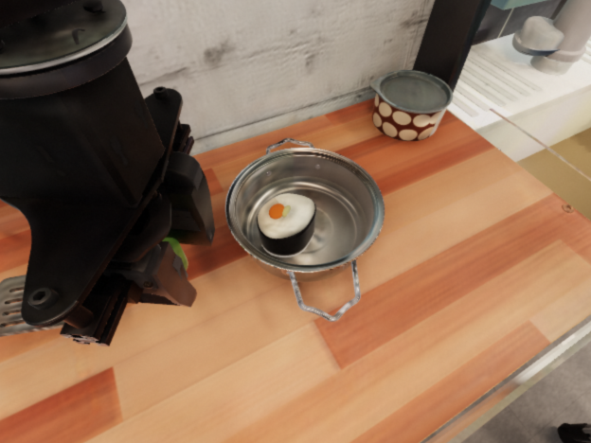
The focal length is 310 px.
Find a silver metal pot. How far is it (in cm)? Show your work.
Pixel: (361, 202)
Edge pixels: (264, 270), (366, 171)
Span in the image = √((366 − 264)² + (270 − 171)²) = 142 px
Actual span ≈ 9.5 cm
Depth = focal length × actual span / span in the image = 310 × 9.5 / 142 = 20.7 cm
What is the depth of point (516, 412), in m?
0.618
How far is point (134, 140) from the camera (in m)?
0.090
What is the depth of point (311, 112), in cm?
28.1
